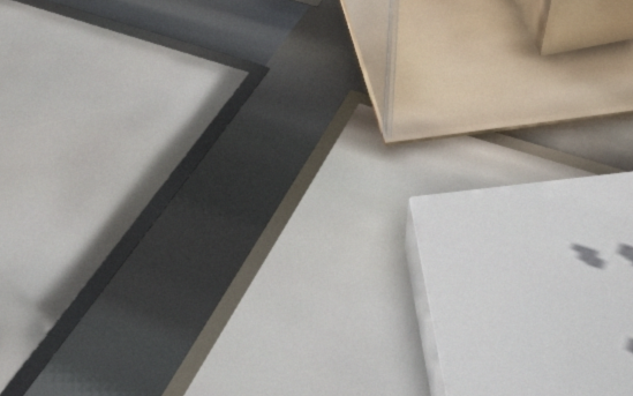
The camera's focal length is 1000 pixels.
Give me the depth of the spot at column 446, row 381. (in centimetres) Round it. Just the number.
24
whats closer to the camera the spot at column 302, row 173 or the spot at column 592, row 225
spot at column 592, row 225
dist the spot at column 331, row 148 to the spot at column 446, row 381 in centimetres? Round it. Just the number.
11
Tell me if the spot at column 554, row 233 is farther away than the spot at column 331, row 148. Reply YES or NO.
NO
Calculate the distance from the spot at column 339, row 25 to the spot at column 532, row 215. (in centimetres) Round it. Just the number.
13
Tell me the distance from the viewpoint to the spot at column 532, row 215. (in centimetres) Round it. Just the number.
27
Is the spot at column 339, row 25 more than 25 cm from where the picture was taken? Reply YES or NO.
YES
